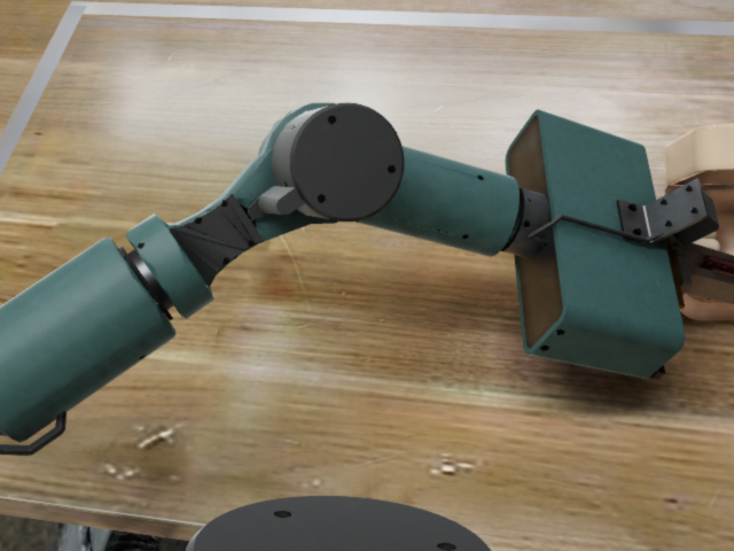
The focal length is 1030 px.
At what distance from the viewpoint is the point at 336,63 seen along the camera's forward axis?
81.9cm

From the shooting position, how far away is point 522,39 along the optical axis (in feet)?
2.698

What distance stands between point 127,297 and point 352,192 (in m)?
0.113

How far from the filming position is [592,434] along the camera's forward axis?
608 mm

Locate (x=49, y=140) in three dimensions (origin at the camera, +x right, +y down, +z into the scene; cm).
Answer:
(-24.5, -10.4, 78.7)

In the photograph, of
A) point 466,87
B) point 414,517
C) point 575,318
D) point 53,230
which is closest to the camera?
point 414,517

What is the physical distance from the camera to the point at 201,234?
493 mm

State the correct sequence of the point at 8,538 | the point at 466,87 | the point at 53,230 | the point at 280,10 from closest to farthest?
the point at 53,230
the point at 466,87
the point at 280,10
the point at 8,538

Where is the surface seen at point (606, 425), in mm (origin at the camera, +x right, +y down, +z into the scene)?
(141, 88, 611)

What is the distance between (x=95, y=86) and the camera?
0.821m

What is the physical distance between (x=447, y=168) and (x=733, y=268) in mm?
196

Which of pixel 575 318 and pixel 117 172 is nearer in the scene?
pixel 575 318

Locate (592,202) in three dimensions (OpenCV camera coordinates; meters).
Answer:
(0.127, -0.041, 0.583)

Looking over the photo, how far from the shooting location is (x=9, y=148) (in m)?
0.784

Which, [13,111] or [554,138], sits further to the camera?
[13,111]

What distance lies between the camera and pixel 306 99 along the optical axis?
0.797m

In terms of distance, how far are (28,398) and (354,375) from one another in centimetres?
23.3

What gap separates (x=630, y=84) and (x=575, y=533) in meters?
0.366

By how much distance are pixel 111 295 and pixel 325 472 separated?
0.197m

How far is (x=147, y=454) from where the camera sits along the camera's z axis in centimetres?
61.7

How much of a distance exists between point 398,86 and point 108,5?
27.7 cm

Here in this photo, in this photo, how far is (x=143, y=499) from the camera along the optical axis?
23.59 inches
